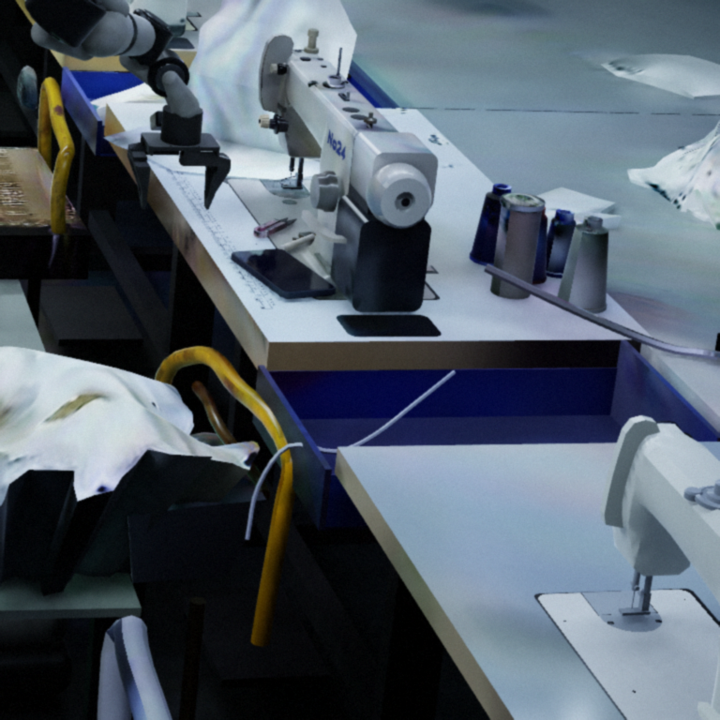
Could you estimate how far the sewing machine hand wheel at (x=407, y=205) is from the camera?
about 3.40 m
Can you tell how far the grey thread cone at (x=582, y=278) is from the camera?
about 3.55 m
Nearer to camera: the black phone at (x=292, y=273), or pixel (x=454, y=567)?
pixel (x=454, y=567)
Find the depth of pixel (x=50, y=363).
about 3.45 m
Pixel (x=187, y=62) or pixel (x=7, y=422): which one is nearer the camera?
pixel (x=7, y=422)
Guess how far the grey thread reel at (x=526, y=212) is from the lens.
about 3.54 m
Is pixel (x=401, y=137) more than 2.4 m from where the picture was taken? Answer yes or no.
yes
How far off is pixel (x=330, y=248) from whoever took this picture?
about 3.60 m
